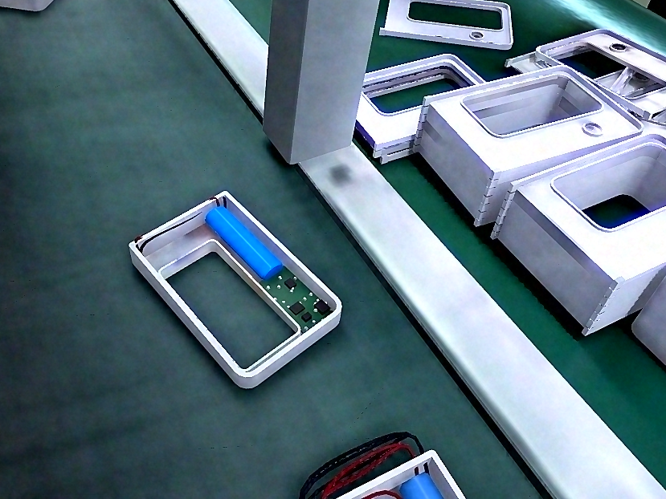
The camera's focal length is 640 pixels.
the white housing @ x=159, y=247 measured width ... 6.4 cm
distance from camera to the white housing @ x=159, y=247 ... 34.3 cm
